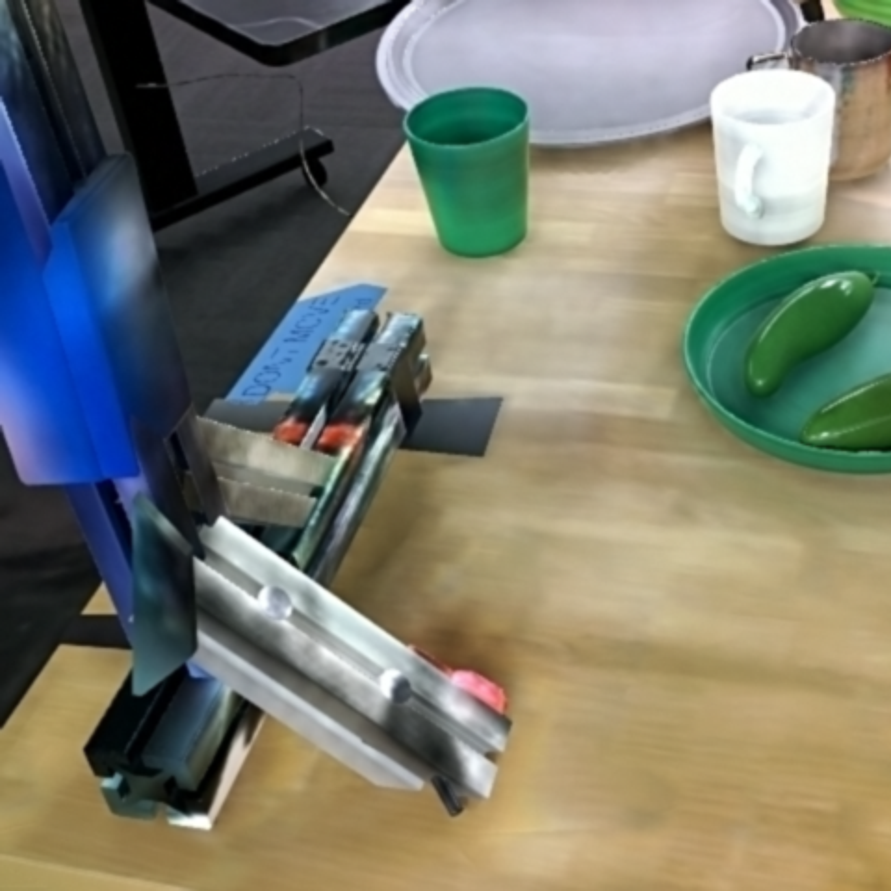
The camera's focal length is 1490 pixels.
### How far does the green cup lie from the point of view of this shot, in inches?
around 33.9 in

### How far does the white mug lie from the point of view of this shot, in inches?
around 33.5 in

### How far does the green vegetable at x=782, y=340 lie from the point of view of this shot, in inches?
around 30.8 in

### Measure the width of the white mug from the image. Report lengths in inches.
around 2.6 in

